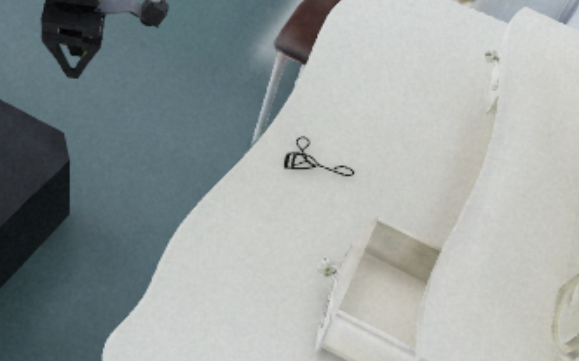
From the lens, pixel x=435, y=271 is about 74.8 centimetres away.
The direct distance between pixel x=316, y=32 and pixel x=360, y=267 works out to 104.4 centimetres.
The camera is separated from pixel x=316, y=32 by 176.3 centimetres.
The distance between the lens and pixel x=555, y=30 is 115.2 centimetres.
Of pixel x=511, y=159 and pixel x=510, y=42, the one farther from the camera is pixel x=510, y=42.
Pixel x=534, y=316 appears at a camera distance of 74.5 centimetres.
